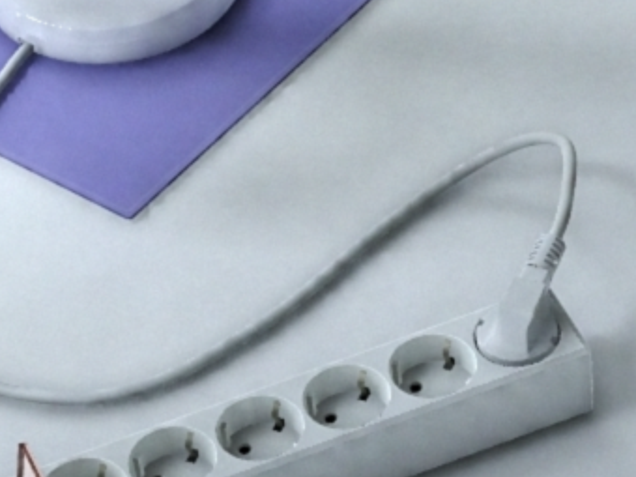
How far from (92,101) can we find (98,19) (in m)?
0.05

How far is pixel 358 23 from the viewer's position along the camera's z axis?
1.85m

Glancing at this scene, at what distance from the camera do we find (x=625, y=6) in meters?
1.84

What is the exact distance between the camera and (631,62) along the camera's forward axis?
5.946 ft

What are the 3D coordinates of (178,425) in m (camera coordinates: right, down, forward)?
(-0.063, 0.084, 1.607)

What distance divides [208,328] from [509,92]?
213 millimetres

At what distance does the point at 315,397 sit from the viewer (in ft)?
5.34

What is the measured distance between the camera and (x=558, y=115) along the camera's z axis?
179.0 centimetres

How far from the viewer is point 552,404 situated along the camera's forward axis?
64.25 inches

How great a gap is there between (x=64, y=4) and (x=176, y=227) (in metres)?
0.16

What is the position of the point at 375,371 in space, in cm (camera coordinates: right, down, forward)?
(2.6, 6.0, 162.0)

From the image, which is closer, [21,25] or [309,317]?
[309,317]

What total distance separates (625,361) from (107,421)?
0.795 feet

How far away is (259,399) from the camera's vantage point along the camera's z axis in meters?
1.62

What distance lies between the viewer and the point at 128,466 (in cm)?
159.2
